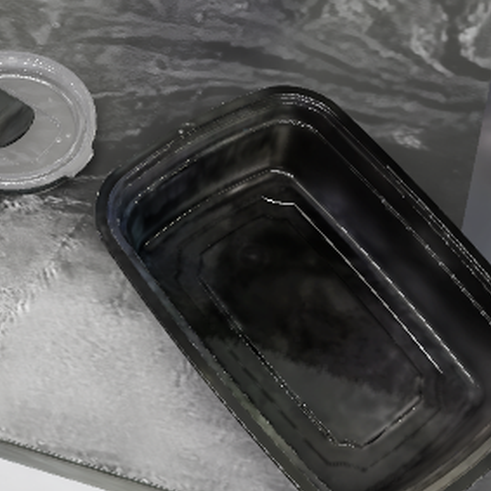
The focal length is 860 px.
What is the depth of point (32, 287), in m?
0.444
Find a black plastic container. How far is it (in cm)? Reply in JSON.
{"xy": [247, 248], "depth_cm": 47.1}
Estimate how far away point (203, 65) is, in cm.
52.2
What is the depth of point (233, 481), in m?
0.419
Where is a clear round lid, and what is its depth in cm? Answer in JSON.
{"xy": [42, 111], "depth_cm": 47.9}
